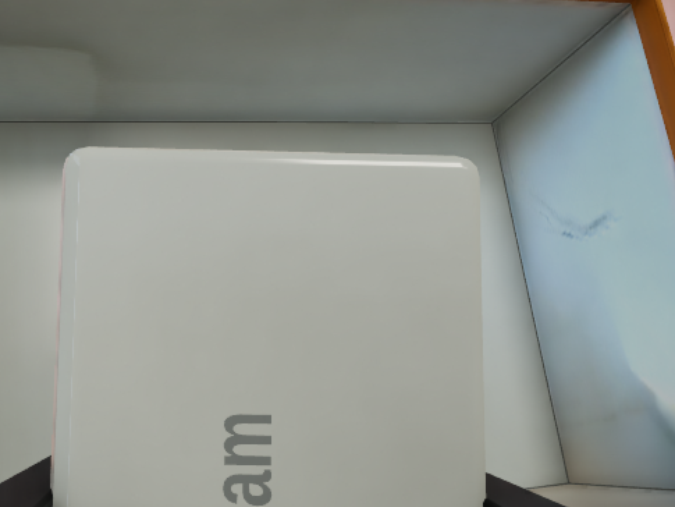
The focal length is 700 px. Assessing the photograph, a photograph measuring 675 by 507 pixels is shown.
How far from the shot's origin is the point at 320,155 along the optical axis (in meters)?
0.093

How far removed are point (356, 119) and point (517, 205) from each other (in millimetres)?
98

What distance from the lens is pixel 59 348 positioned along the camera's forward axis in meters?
0.082

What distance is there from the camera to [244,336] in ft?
0.284

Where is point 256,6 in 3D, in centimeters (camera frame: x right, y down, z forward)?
(-3.3, -9.6, 27.5)

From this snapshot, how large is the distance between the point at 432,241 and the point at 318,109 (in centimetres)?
28.1

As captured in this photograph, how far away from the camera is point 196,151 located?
89mm

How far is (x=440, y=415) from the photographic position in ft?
0.297

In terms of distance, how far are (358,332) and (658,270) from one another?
26.2cm

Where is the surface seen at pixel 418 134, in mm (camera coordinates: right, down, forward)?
(40, -64, 399)

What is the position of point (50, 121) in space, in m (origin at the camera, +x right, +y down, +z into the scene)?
(-0.138, -0.064, 0.320)

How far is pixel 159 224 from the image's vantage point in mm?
86

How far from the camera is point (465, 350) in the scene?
92 millimetres

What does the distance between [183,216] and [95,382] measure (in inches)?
0.93

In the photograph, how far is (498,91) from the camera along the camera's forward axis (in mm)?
385

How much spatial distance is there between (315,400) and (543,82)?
327 millimetres

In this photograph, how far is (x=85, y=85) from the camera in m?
0.299
